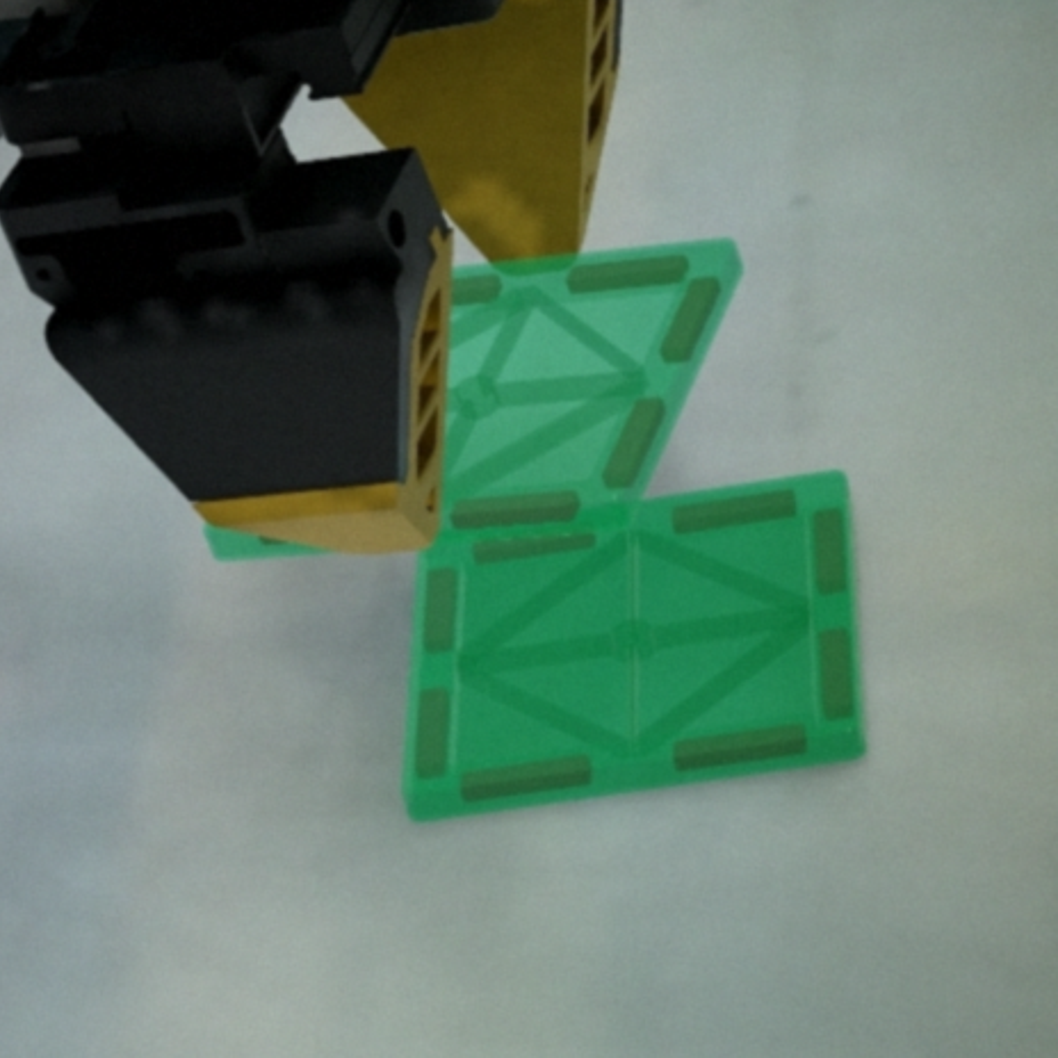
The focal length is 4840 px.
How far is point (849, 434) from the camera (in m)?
0.845
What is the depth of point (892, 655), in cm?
78.9
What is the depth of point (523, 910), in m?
0.756
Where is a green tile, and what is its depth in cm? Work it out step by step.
Pixel: (498, 680)
Opposite edges: (408, 677), (859, 612)
Size in pixels = sqrt((859 - 408)^2 + (677 - 612)^2) = 456 px
Physical size: about 7.5 cm
Depth = focal length * physical size / size in pixels = 4840 * 7.5 / 456 = 79.6 cm
